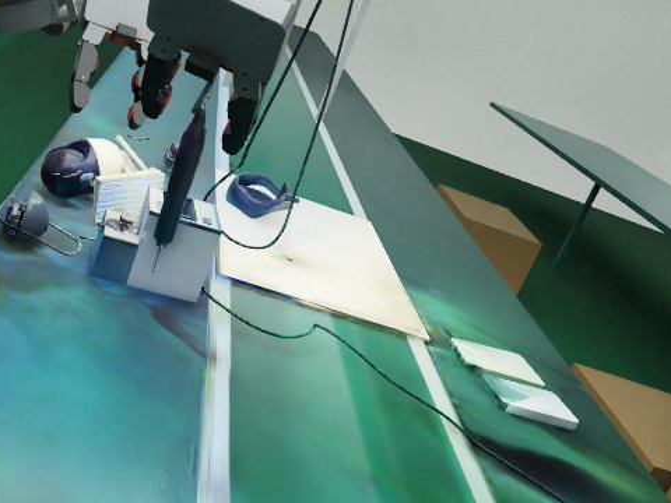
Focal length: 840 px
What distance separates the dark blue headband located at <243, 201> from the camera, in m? around 2.01 m
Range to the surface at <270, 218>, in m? around 2.06 m
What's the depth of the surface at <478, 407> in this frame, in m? around 1.57 m
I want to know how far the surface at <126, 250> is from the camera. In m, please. around 1.42 m
